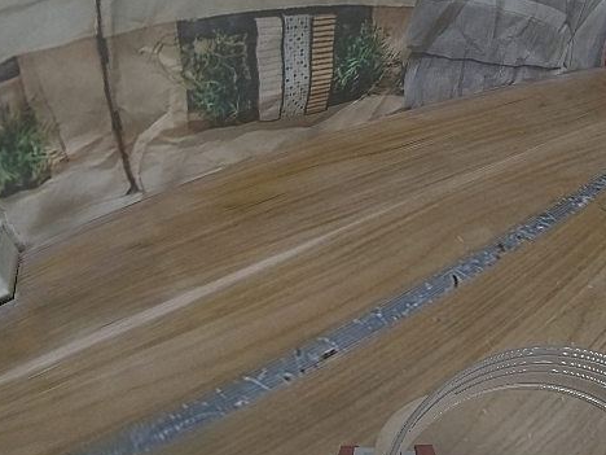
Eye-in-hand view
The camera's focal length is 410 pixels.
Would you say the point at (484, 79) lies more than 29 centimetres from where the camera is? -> yes
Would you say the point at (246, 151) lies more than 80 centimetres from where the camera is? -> no
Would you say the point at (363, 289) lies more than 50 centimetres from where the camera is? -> no
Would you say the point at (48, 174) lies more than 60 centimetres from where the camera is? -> no
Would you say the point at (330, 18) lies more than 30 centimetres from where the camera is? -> yes
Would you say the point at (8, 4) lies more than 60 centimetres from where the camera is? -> no
